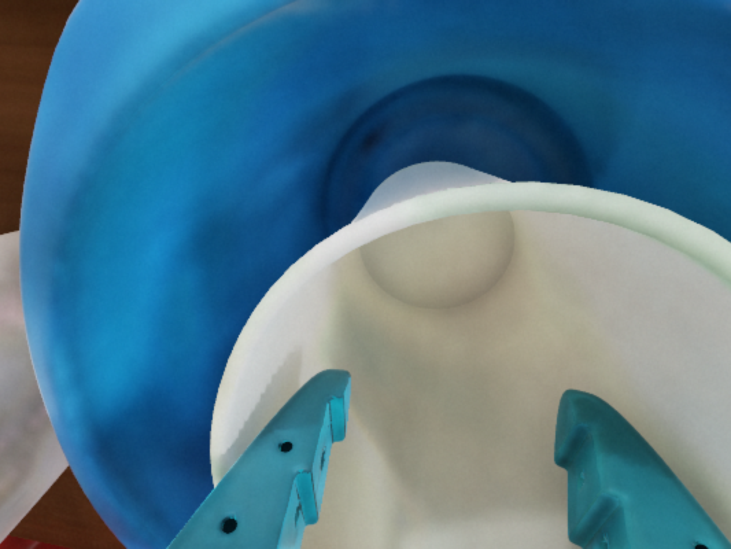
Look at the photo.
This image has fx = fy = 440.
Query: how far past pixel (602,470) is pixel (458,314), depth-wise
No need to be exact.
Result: Approx. 8 centimetres.
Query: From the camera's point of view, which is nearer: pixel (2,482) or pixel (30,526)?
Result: Pixel (2,482).
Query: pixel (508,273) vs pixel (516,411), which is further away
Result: Pixel (508,273).
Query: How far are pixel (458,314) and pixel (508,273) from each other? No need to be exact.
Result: Approx. 2 centimetres.
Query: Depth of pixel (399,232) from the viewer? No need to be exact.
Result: Approx. 13 centimetres.
